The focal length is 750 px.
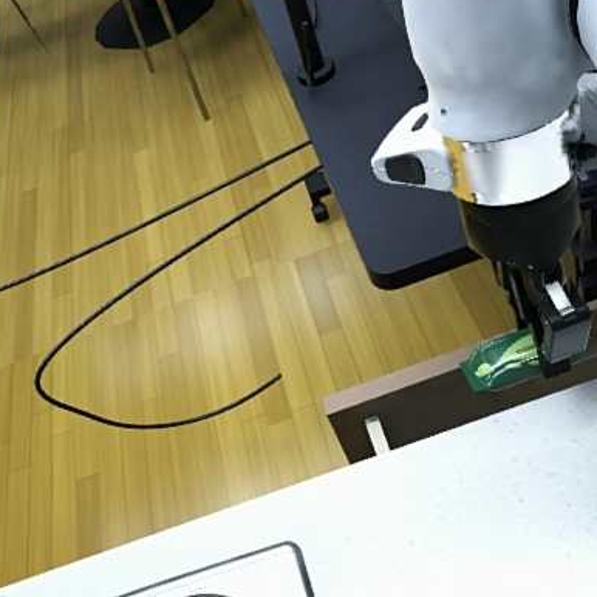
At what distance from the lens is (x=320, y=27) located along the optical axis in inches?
38.41

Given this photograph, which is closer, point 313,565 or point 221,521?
point 313,565

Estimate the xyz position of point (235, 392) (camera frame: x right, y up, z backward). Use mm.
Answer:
(-145, -217, -1741)

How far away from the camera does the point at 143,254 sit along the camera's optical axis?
2145 millimetres

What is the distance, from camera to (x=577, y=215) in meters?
0.490

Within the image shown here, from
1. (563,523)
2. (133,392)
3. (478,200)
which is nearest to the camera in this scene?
(478,200)

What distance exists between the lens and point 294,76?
3.014ft

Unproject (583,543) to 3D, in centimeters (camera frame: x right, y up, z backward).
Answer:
(18.6, -16.0, -48.7)

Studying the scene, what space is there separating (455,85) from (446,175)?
66 millimetres

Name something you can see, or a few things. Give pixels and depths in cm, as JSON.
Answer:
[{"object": "green snack pack", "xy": [501, 367], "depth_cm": 57.5}]

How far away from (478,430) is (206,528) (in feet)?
0.715

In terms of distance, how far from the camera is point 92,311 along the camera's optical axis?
205.0 cm

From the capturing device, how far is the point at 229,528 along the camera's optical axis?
56.3 cm

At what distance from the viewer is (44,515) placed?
166.8 cm

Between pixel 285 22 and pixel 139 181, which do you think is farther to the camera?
pixel 139 181

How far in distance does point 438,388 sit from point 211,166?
5.823ft

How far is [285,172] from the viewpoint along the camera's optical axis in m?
2.206

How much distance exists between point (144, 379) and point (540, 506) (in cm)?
143.9
